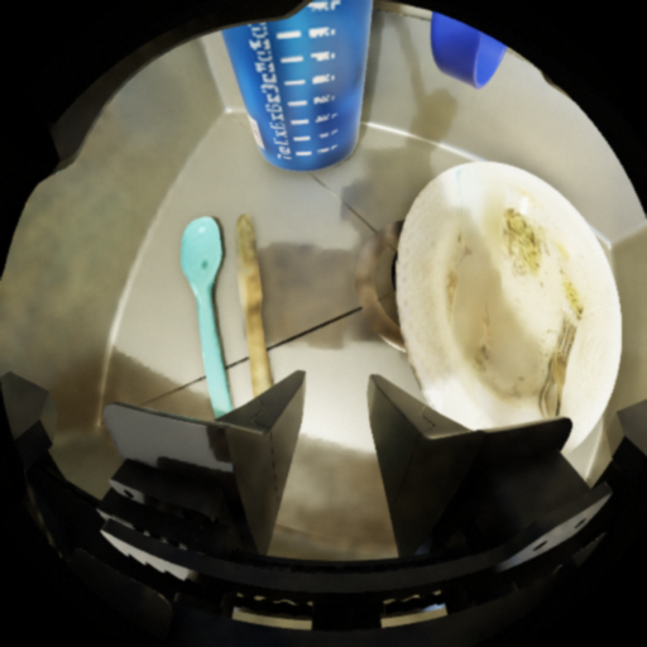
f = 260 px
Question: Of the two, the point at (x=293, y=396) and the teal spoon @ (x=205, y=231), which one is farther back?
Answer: The teal spoon @ (x=205, y=231)

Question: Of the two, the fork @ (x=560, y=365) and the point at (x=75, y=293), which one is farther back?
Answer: The fork @ (x=560, y=365)

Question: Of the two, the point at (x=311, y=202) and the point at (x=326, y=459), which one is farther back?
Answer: The point at (x=311, y=202)

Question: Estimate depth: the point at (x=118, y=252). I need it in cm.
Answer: 17.6 centimeters

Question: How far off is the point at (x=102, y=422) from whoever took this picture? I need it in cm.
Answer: 18.1 centimeters

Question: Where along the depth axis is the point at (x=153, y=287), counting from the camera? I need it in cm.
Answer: 19.8 centimeters

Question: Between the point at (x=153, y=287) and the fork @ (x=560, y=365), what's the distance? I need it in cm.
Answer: 37.4 centimeters

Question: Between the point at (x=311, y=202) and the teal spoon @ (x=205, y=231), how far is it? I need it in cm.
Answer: 9.4 centimeters

